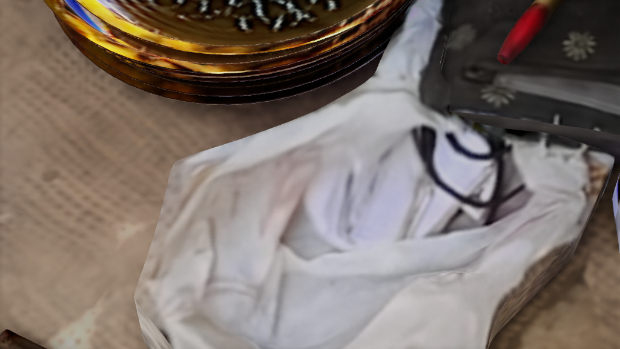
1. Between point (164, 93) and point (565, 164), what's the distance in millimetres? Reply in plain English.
About 178mm apart.
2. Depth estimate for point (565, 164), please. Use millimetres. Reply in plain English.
It's about 596mm away.
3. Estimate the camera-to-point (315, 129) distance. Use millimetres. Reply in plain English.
Maybe 598mm.
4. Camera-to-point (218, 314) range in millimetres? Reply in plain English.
It's about 567mm away.
